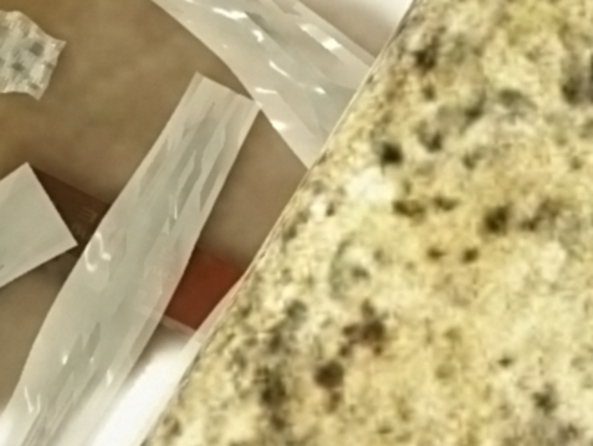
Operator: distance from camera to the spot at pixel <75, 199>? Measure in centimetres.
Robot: 74.0
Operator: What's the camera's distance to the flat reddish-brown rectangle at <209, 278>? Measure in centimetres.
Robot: 73.5
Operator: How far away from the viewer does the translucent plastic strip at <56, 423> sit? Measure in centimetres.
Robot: 72.4
